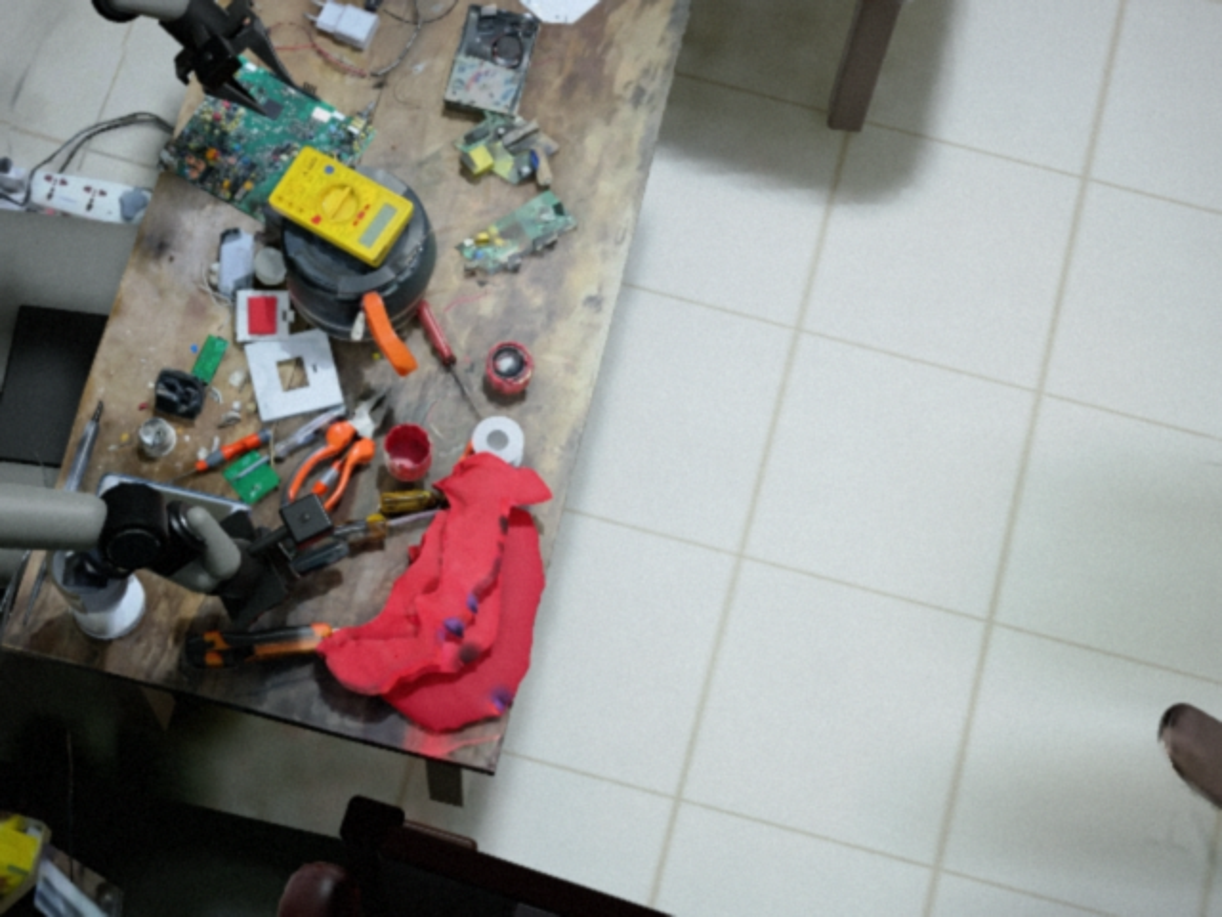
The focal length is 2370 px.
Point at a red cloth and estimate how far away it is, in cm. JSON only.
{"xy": [426, 639], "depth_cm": 236.2}
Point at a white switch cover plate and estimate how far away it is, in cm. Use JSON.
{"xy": [270, 392], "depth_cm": 249.5}
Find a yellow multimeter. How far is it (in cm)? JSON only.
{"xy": [304, 197], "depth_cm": 243.1}
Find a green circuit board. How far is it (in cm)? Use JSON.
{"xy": [541, 224], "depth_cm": 257.8}
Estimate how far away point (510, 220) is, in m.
2.580
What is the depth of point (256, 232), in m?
2.549
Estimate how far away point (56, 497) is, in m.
2.132
